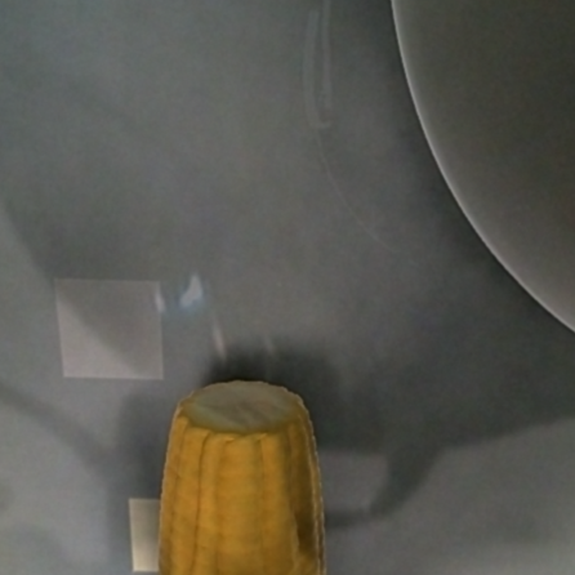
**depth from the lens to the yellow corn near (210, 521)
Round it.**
10 centimetres

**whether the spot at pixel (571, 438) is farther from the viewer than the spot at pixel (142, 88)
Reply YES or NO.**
YES

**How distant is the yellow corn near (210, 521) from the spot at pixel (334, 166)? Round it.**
10 centimetres

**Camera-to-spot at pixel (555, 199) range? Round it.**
7 centimetres

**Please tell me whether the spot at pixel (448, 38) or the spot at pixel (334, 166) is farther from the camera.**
The spot at pixel (334, 166)

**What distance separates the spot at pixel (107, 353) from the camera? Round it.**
14 centimetres

